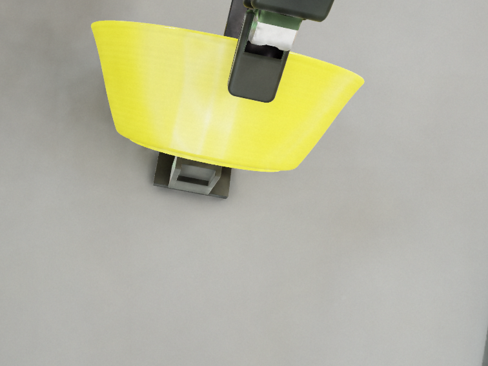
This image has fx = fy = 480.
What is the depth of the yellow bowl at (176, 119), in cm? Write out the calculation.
True span ≈ 13.6 cm
Edge pixels: (103, 77), (331, 122)
Span in the image = sqrt((331 - 103)^2 + (122 - 77)^2) = 232 px
Distance from the camera = focal length * true span / span in the image = 480 * 13.6 / 232 = 28.1 cm
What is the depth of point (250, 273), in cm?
35.9
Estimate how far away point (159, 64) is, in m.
0.25
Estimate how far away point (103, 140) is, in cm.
37.6
